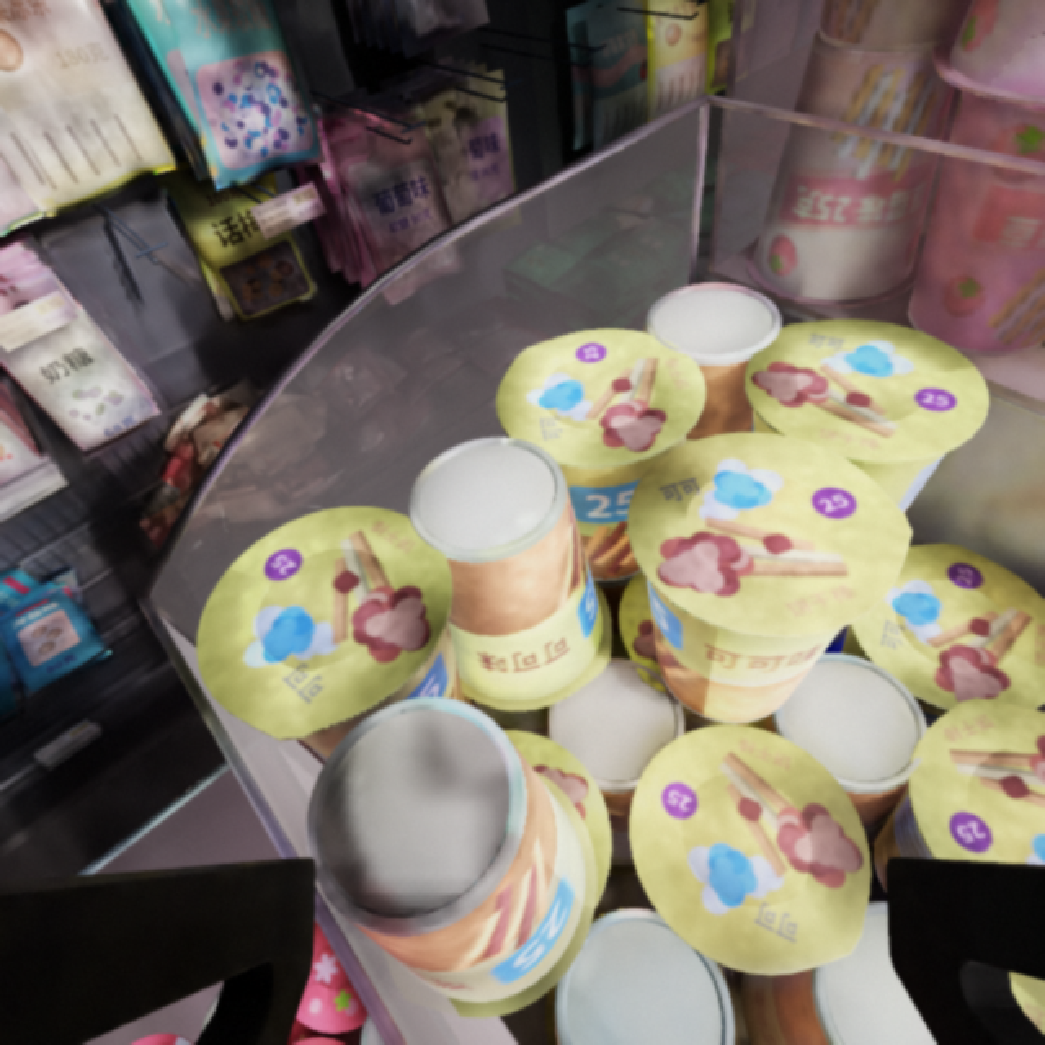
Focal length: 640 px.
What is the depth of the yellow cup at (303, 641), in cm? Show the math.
Actual span ≈ 6.8 cm
Edges: (204, 683), (452, 580)
Span in pixels = √((452 − 204)² + (683 − 580)²) = 269 px
Distance from the camera = focal length × actual span ÷ span in pixels = 640 × 6.8 ÷ 269 = 16.2 cm
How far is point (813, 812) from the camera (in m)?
0.199
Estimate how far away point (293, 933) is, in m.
0.079
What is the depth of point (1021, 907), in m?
0.065
